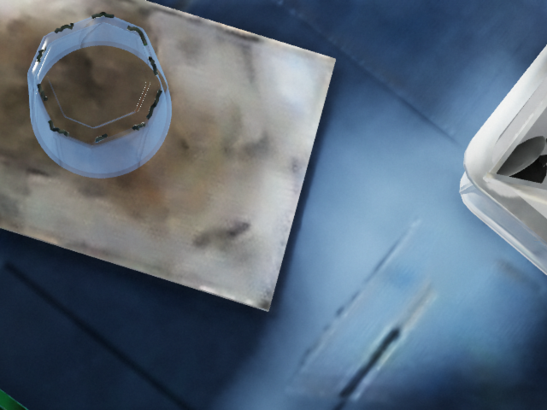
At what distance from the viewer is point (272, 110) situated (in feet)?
2.704

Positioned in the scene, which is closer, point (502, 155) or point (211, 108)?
point (502, 155)

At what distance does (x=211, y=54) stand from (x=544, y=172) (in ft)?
0.618

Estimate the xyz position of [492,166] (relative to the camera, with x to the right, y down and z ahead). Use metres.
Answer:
(0.104, -0.018, 0.733)

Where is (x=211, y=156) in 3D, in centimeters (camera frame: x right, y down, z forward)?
(-3.3, -2.5, 81.8)

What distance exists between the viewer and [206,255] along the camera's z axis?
809 millimetres

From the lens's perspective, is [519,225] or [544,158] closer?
[519,225]

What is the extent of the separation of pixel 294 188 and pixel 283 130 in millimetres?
32

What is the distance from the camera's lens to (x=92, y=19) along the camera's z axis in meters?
0.753

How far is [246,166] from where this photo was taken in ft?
2.685

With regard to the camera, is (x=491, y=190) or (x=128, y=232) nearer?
(x=491, y=190)

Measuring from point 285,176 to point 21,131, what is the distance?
0.140m

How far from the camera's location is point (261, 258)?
0.812m

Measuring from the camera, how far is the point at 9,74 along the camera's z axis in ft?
2.676

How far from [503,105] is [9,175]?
258 mm

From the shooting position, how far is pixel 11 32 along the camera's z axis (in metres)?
0.819

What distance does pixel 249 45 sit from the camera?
829mm

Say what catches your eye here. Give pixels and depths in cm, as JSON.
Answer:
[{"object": "teaspoon", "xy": [517, 158], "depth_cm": 80.6}, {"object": "clear glass", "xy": [103, 120], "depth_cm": 74.8}]
